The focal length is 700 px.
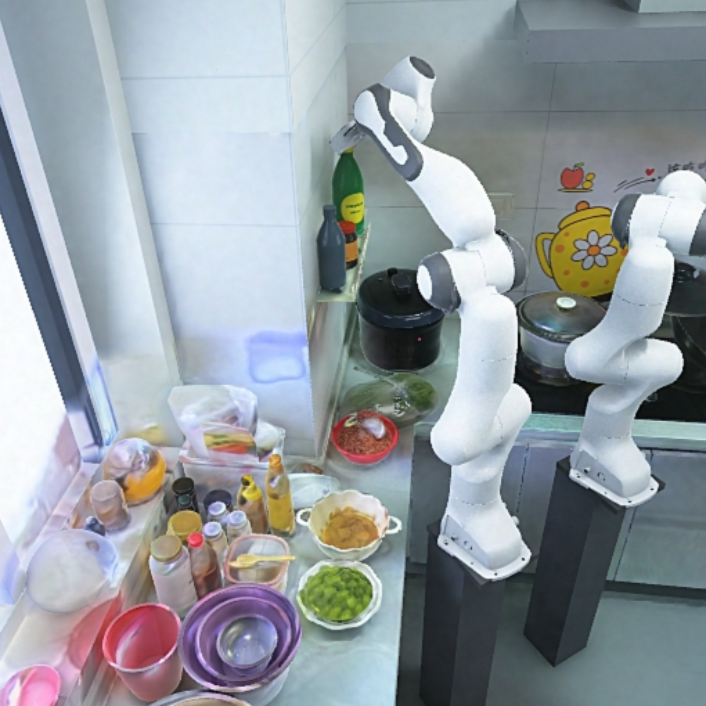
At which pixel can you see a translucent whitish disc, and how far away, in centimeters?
(58, 571), 136.3 centimeters

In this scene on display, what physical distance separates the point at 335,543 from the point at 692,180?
1.115 metres

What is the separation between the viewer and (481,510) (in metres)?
1.564

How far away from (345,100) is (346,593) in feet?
4.598

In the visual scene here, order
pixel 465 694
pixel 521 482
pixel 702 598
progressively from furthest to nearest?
pixel 702 598, pixel 521 482, pixel 465 694

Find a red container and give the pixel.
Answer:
[140,647]

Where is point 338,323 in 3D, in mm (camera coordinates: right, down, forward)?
(-46, -92, 2169)

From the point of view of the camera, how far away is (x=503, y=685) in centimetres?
217.3

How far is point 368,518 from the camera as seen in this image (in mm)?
1695

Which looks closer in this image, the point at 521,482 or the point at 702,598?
the point at 521,482

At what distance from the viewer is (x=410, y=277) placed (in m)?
2.239

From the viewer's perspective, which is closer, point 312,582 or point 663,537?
point 312,582

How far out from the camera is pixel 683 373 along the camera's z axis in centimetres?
216.1

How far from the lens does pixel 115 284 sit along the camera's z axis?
5.037 ft

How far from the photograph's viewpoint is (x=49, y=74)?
129.0 cm

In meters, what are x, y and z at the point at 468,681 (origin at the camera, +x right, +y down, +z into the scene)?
(0.322, 0.917, 1.937)

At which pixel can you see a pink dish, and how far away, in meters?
(31,699), 1.230 meters

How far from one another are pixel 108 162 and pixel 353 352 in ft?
3.745

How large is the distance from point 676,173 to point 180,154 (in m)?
1.053

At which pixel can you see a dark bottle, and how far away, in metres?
[328,276], 1.691 metres

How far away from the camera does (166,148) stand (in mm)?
1418
